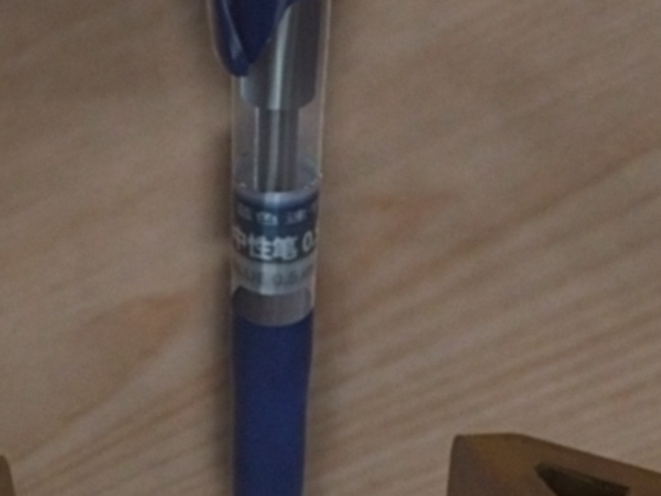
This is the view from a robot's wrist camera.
- How far away from the viewer does the blue pen at (267,285) sit (metres)? A rough figure will do. Leave out the unit.
= 0.14
- Which lies at a shorter distance from the camera: the spot at pixel (328,134) or the spot at pixel (572,463)?
= spot at pixel (572,463)
- does the spot at pixel (90,392) exceed 0.3 m in distance from the camera
True or false?
= false
